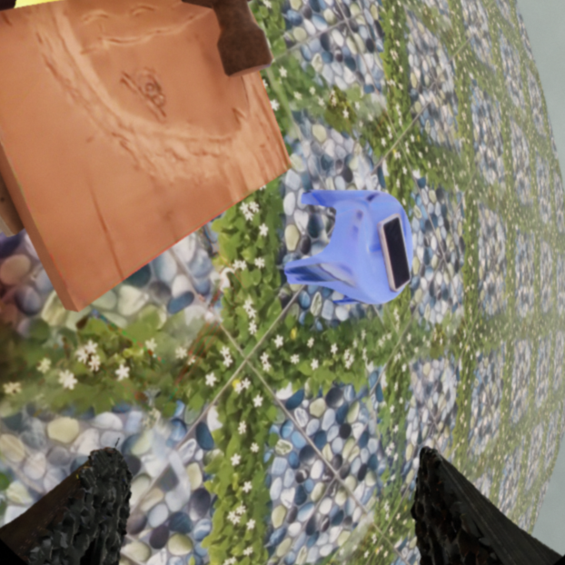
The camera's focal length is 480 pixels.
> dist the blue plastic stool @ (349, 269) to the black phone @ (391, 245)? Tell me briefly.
approx 0.106 m
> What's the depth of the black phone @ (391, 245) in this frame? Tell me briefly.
Around 0.879 m.
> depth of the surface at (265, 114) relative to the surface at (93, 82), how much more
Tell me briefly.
Close to 0.081 m.
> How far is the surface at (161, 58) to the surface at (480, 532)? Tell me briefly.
Looks like 0.254 m.
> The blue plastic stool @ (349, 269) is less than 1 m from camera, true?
Yes
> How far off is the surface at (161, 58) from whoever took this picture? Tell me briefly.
It's 0.236 m away.
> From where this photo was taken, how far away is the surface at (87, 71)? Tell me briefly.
It's roughly 0.209 m from the lens.
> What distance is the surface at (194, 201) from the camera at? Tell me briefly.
About 0.256 m.
